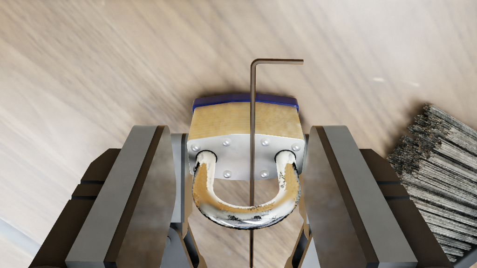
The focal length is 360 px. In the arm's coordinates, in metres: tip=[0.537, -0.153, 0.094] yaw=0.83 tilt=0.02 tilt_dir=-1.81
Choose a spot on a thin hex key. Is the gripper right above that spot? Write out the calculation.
Thin hex key: pixel (255, 63)
Where the gripper would land: (243, 31)
Error right in the image ≈ 0.005 m
Error up in the image ≈ 0.000 m
Image right, in the arm's axes = (cos(yaw), sin(yaw)) = (cos(0.83), sin(0.83)) = (0.675, 0.738)
Image up, in the arm's axes = (-sin(yaw), cos(yaw)) = (-0.738, 0.675)
Move = error right · image right + error up · image up = 0.005 · (0.675, 0.738) + 0.000 · (-0.738, 0.675) = (0.003, 0.004) m
Target = tip + move = (0.537, -0.153) + (0.003, 0.004) = (0.540, -0.149) m
Length of the move = √(0.003² + 0.004²) = 0.005 m
Lined up (within 0.02 m)? 0.005 < 0.02, so yes
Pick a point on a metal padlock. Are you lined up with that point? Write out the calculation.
Metal padlock: pixel (230, 117)
Where the gripper would land: (243, 31)
Error right in the image ≈ -0.006 m
Error up in the image ≈ -0.031 m
Image right, in the arm's axes = (cos(yaw), sin(yaw)) = (cos(0.83), sin(0.83)) = (0.675, 0.738)
Image up, in the arm's axes = (-sin(yaw), cos(yaw)) = (-0.738, 0.675)
Move = error right · image right + error up · image up = -0.006 · (0.675, 0.738) + (-0.031) · (-0.738, 0.675) = (0.019, -0.025) m
Target = tip + move = (0.537, -0.153) + (0.019, -0.025) = (0.556, -0.178) m
Length of the move = √(0.019² + (-0.025)²) = 0.031 m
Lined up (within 0.02 m)? 0.031 ≥ 0.02, so no
